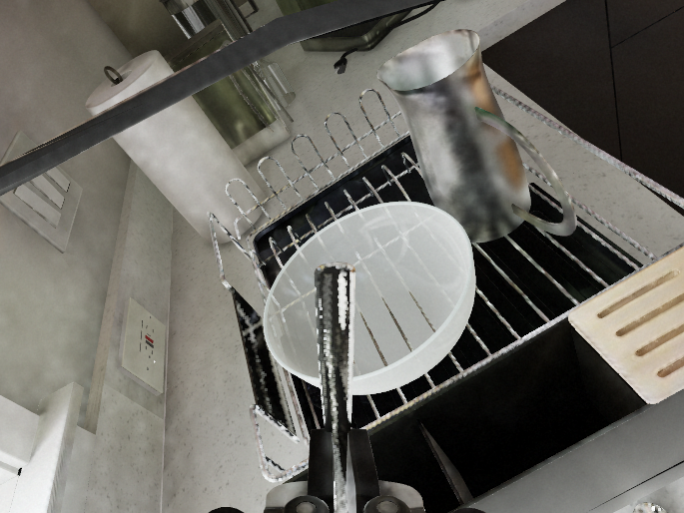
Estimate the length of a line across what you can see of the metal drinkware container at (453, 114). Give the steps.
True size ≈ 17.7 cm
Endpoints: (414, 45), (517, 227)
Apparent size = √((517 − 414)² + (227 − 45)²) = 209 px
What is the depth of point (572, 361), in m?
0.304
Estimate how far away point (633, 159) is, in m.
1.190
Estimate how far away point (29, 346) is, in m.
0.552
